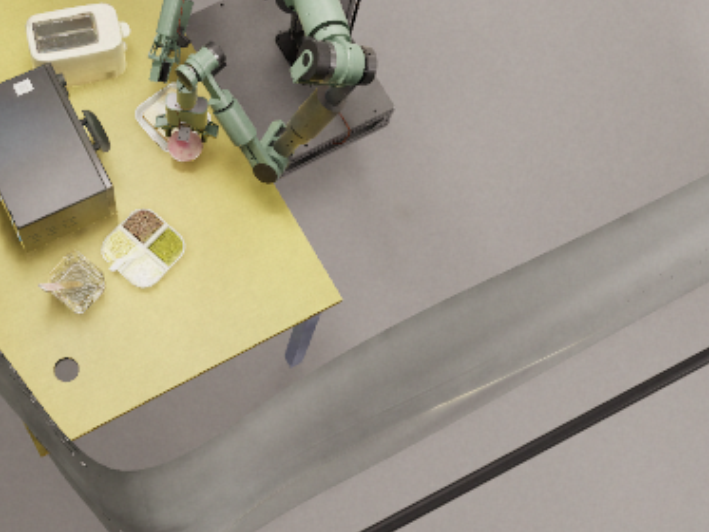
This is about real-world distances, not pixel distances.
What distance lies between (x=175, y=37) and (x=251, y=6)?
726 mm

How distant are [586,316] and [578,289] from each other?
1.666ft

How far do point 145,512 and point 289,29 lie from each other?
1891 mm

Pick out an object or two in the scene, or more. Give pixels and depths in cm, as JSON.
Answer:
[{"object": "black toaster oven", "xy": [23, 120], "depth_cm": 289.4}, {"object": "translucent grey curtain", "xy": [230, 491], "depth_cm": 245.7}, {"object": "white toaster", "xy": [63, 40], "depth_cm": 303.8}, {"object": "metal wire basket", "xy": [95, 287], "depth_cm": 298.3}]

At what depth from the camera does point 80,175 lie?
287.2cm

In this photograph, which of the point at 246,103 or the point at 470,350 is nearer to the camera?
the point at 470,350

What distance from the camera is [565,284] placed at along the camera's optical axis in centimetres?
226.7

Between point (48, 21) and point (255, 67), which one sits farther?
point (255, 67)

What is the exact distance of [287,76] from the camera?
143.47 inches

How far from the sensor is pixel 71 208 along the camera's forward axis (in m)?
2.861

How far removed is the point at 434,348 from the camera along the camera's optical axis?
2.227 metres

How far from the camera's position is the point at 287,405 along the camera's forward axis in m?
1.920

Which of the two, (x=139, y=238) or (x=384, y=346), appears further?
(x=139, y=238)

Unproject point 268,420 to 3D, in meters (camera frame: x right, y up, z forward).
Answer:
(-0.131, -0.238, 1.944)

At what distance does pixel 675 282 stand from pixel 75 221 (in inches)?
60.71

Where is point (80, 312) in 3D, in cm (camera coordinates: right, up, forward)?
(-64.6, -11.0, 296.6)

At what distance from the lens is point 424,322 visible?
1.890m

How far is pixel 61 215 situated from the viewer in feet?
9.428
